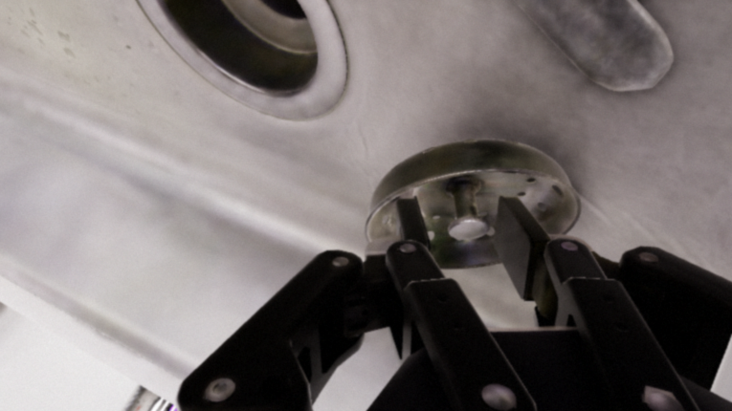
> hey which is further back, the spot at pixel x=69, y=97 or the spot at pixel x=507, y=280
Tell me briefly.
Probably the spot at pixel x=69, y=97.
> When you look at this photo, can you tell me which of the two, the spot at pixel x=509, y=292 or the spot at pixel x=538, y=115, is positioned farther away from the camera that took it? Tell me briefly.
The spot at pixel x=509, y=292 sits farther back.
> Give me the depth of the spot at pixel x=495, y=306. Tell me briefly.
About 10.0 in from the camera.
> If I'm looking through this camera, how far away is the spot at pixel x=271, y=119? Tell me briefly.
Somewhere near 9.8 in.
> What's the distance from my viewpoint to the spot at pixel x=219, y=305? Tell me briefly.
Around 10.3 in.
